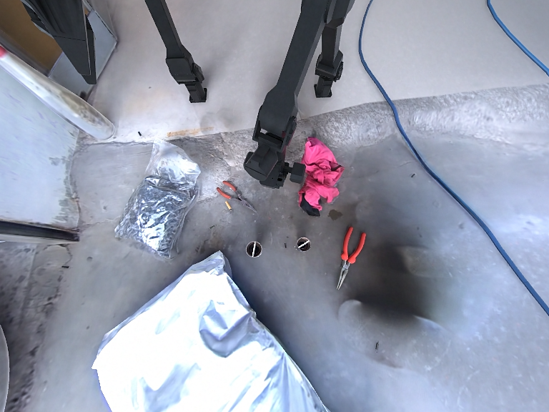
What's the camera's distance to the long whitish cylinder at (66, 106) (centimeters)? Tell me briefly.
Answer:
About 45.9 centimeters from the camera.
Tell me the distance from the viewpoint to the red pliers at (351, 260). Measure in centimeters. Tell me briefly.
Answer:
Roughly 49.9 centimeters from the viewpoint.
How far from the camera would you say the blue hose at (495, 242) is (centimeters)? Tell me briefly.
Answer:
The depth is 52.3 centimeters.
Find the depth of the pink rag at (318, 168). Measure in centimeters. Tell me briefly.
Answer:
Close to 54.6 centimeters.
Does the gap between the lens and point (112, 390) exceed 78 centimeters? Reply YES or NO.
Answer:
NO
